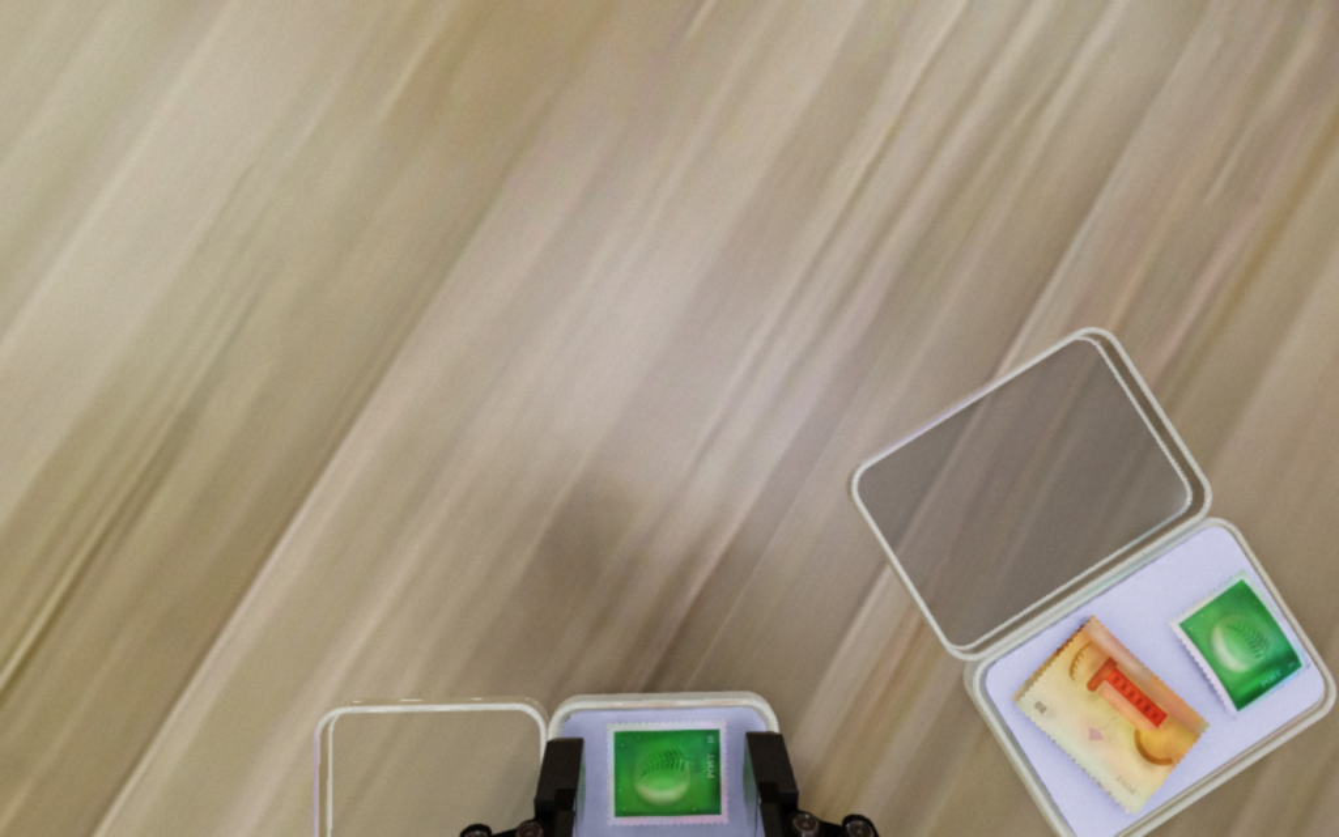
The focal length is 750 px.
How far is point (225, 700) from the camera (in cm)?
19.4
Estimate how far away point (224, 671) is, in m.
0.194
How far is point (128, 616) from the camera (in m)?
0.194
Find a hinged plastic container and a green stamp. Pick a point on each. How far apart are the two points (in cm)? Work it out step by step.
Hinged plastic container: pixel (980, 532), depth ≈ 19.8 cm
Green stamp: pixel (659, 774), depth ≈ 18.6 cm
Difference in the image plane ≈ 10.3 cm
Depth difference = 19.8 − 18.6 = 1.2 cm
Total distance = √(difference in the image plane² + depth difference²) = √(10.3² + 1.2²) = 10.4 cm
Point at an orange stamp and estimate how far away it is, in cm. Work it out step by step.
Pixel: (1104, 717)
Edge pixels: (1055, 661), (1172, 770)
Span in pixels = √((1172 − 1055)² + (770 − 661)²) = 160 px
True span ≈ 3.9 cm
Depth = focal length × true span ÷ span in pixels = 750 × 3.9 ÷ 160 = 18.3 cm
